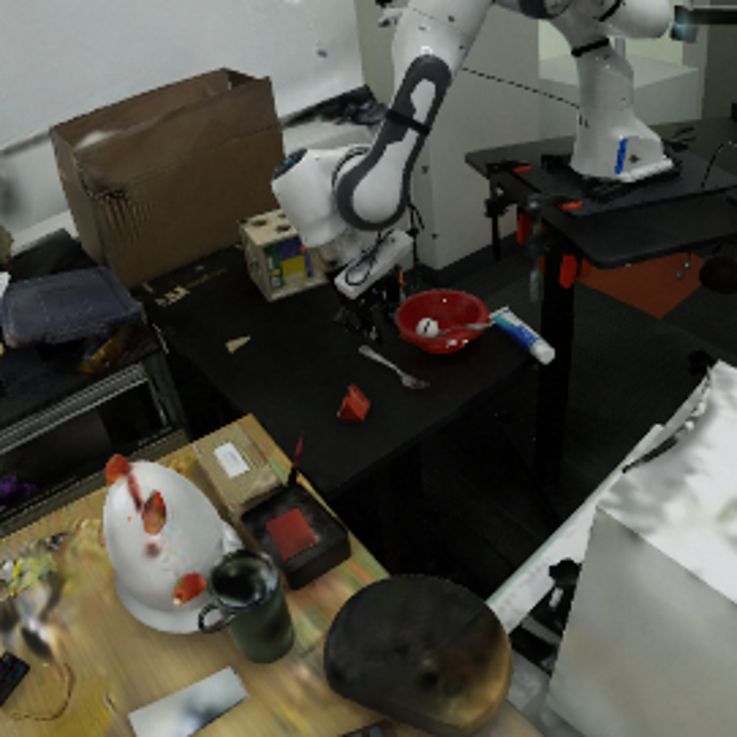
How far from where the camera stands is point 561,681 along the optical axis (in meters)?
0.690

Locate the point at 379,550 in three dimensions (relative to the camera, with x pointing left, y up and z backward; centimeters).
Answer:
(-2.9, -49.2, -175.4)

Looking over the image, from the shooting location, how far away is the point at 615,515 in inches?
19.37

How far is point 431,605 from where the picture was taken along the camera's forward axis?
0.703 m

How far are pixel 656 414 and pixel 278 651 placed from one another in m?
1.709

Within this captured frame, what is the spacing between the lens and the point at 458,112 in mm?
2386

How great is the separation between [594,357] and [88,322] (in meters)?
1.788

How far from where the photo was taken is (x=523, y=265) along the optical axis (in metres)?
2.890

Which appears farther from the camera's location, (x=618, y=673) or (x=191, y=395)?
(x=191, y=395)

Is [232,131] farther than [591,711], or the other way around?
[232,131]

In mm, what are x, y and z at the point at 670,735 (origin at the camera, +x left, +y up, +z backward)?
(-305, -371, -554)

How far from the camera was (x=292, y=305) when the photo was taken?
4.551 feet

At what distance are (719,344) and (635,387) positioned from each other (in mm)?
477

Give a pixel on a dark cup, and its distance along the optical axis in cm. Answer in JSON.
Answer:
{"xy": [254, 583], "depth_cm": 68.5}

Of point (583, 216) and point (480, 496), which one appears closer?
point (583, 216)

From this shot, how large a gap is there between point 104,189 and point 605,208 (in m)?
1.048

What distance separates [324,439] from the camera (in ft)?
3.479

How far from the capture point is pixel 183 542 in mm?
691
